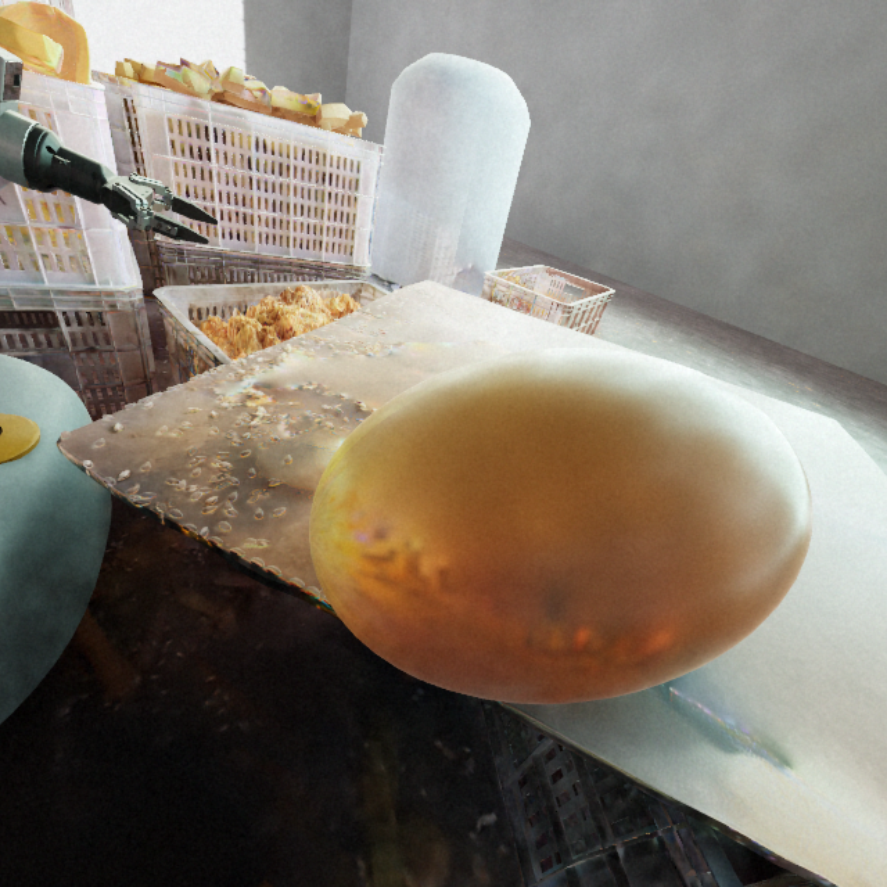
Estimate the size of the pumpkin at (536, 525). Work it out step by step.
Physical size: about 27.4 cm
Endpoints: (309, 525), (811, 525)
Size in pixels = 811 - 309 = 502 px
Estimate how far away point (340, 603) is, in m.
0.213
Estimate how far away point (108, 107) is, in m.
1.100
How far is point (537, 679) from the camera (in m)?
0.199
